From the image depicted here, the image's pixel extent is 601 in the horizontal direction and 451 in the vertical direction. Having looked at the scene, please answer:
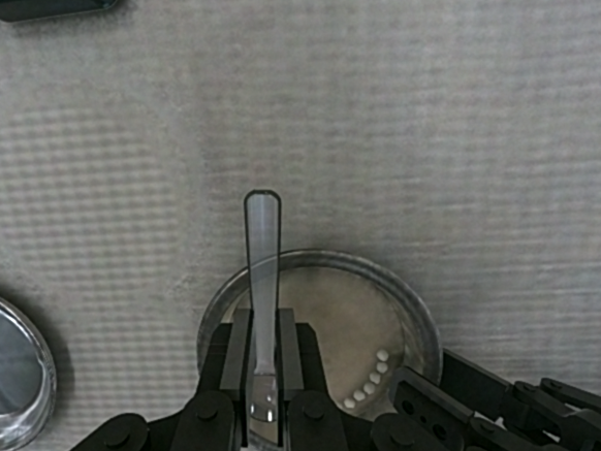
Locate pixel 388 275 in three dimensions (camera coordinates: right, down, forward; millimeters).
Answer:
(42, 27, 165)

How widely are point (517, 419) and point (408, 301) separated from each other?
7.8 centimetres

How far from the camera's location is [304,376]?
8.8 centimetres

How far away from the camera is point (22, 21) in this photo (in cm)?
16.2

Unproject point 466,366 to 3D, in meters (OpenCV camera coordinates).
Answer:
(0.088, 0.081, 0.183)

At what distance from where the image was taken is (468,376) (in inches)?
7.18

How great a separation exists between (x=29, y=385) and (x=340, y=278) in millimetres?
245

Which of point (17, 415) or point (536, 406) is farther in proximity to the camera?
point (17, 415)

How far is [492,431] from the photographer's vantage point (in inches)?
5.28

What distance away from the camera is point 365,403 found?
200 mm

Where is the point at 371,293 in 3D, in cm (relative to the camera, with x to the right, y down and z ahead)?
(3.8, 4.2, 18.6)

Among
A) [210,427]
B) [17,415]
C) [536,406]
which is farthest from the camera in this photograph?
[17,415]

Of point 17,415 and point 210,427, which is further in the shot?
point 17,415

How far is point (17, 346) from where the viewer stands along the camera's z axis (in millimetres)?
205

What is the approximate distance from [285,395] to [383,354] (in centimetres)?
12.5

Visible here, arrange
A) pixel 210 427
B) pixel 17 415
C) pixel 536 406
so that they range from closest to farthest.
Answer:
1. pixel 210 427
2. pixel 536 406
3. pixel 17 415

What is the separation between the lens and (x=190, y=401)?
72 millimetres

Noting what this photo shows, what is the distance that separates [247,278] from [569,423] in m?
0.159

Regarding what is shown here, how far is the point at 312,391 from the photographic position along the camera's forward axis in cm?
7.8

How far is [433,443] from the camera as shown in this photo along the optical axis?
68 millimetres

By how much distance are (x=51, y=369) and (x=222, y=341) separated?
0.185 meters
